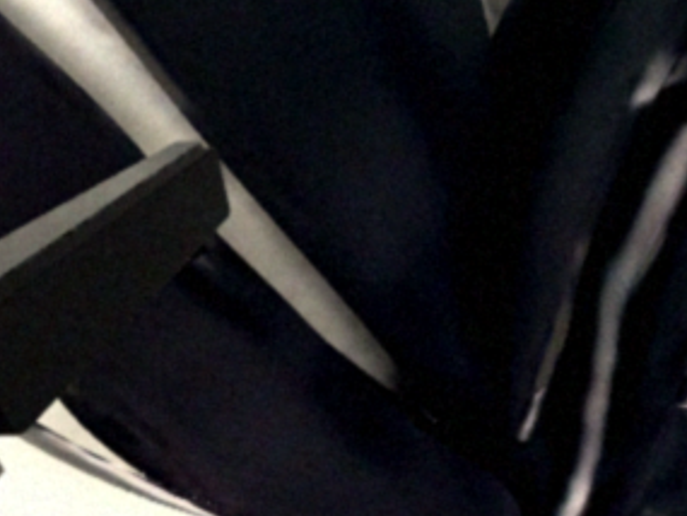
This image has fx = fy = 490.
Operator: what is distance of point (529, 145) to the camera
Robot: 5.8 inches
Operator: what is distance of point (502, 100) to the camera
Robot: 5.7 inches
Operator: the camera and point (456, 309) more than 4.4 inches apart?
Robot: yes
Operator: Checking: how far is point (464, 47) from point (27, 121)?
Robot: 4.2 inches
Operator: Compute the depth of point (464, 47) in camera coordinates.
Robot: 5.4 inches
